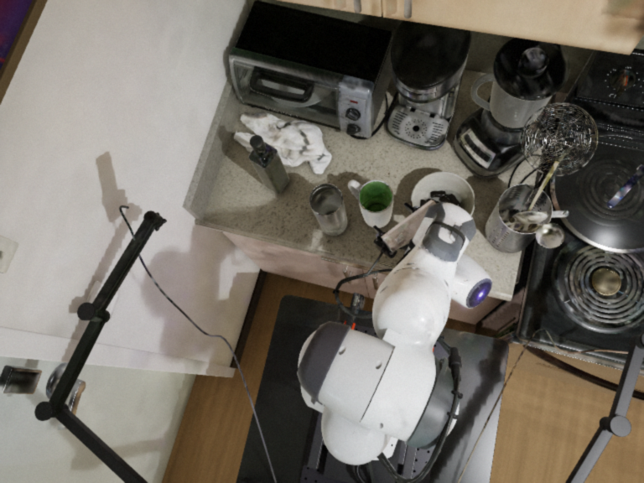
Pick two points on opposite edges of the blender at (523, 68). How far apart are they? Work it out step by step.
Physical span ~ 15.2 cm
Edges: (493, 64), (568, 76)
Apparent span = sqrt((568 - 493)**2 + (76 - 64)**2) = 76 px
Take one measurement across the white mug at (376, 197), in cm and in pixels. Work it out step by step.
Physical span ~ 8.7 cm
Edges: (359, 207), (392, 190)
Apparent span = sqrt((392 - 359)**2 + (207 - 190)**2) = 37 px
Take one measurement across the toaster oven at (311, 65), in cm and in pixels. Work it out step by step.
Physical span ~ 40.9 cm
Edges: (235, 44), (388, 87)
Apparent span = sqrt((388 - 235)**2 + (87 - 44)**2) = 159 px
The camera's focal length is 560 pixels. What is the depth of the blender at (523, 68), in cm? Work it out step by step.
Depth = focal length * physical span / apparent span = 560 * 15.2 / 76 = 112.0 cm
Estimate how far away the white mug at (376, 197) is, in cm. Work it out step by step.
Depth = focal length * physical span / apparent span = 560 * 8.7 / 37 = 131.7 cm
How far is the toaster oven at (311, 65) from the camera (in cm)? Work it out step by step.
Depth = focal length * physical span / apparent span = 560 * 40.9 / 159 = 144.1 cm
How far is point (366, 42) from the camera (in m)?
1.375
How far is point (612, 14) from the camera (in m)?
0.810
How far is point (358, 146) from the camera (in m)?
1.530
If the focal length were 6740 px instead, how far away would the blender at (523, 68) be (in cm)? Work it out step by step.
Depth = focal length * physical span / apparent span = 6740 * 15.2 / 76 = 1348.0 cm
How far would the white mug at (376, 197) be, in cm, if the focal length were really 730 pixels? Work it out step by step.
Depth = focal length * physical span / apparent span = 730 * 8.7 / 37 = 171.6 cm
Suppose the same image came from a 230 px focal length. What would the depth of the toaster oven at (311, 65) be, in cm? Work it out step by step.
Depth = focal length * physical span / apparent span = 230 * 40.9 / 159 = 59.2 cm
